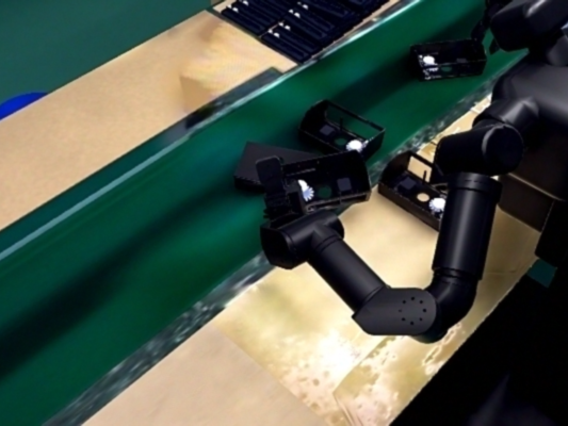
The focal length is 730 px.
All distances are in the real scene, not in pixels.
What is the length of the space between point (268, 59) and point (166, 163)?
0.503 metres

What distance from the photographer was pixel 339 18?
7.265 feet

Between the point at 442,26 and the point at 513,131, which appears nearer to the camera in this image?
the point at 513,131

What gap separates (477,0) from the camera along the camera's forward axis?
93.30 inches

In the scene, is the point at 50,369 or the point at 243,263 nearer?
the point at 50,369

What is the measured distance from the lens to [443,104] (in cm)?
202.9

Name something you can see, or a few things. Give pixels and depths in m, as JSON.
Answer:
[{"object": "long tan board", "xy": [166, 78], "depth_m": 2.122}]

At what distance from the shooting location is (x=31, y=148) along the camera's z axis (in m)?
1.936

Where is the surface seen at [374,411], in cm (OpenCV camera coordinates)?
(17.7, 38.9, 141.7)

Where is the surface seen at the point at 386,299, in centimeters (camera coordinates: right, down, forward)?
(16.5, 14.0, 116.4)

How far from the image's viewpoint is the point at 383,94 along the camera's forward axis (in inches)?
81.28

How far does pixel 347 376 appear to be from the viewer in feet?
4.819

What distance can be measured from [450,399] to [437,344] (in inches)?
16.98

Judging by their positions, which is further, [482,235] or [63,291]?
[63,291]

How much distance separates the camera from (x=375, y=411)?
1417 millimetres

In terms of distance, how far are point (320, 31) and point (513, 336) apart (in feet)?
3.432

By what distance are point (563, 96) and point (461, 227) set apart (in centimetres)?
29.2

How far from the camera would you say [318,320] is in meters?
1.559
